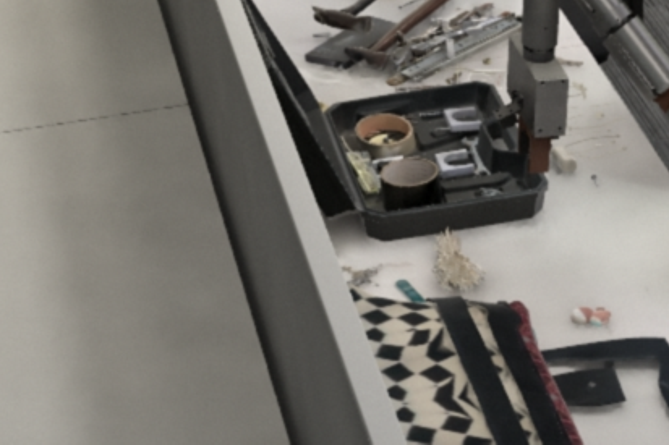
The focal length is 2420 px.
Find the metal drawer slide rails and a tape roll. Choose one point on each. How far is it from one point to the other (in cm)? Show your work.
Metal drawer slide rails: at (418, 67), depth ≈ 387.6 cm
Tape roll: at (387, 151), depth ≈ 360.7 cm
Difference across the image ≈ 14.3 cm
Depth difference = 387.6 − 360.7 = 26.9 cm
Total distance = √(difference across the image² + depth difference²) = √(14.3² + 26.9²) = 30.5 cm
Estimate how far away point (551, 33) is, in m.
3.155
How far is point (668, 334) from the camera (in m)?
3.138
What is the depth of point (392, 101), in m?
3.712
